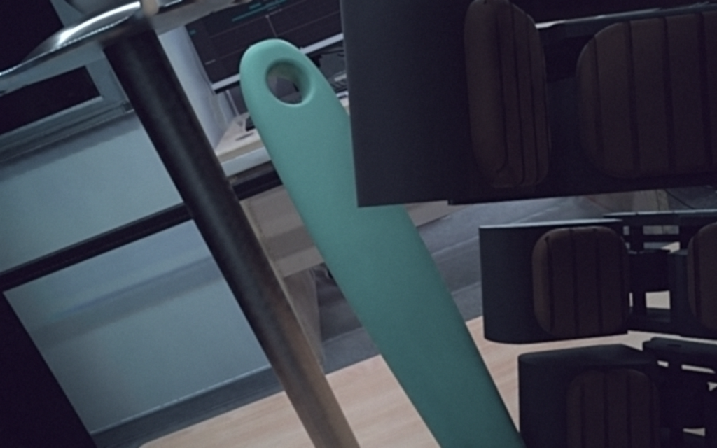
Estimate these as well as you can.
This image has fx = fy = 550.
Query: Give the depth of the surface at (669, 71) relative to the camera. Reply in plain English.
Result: The distance from the camera to the surface at (669, 71) is 62 mm.
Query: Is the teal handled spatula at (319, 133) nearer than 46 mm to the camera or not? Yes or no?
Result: No.
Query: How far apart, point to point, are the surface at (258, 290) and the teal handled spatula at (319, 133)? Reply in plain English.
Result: The direct distance between the surface at (258, 290) and the teal handled spatula at (319, 133) works out to 130 mm.
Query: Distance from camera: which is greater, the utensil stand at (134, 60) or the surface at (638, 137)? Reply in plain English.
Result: Looking at the utensil stand at (134, 60) and the surface at (638, 137), the one further back is the utensil stand at (134, 60).
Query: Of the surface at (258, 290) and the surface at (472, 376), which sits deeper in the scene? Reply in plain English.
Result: In terms of distance to the camera, between the surface at (258, 290) and the surface at (472, 376) the larger belongs to the surface at (258, 290).
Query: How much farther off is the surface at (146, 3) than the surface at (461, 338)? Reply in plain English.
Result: The depth of the surface at (146, 3) exceeds that of the surface at (461, 338) by 33 mm.
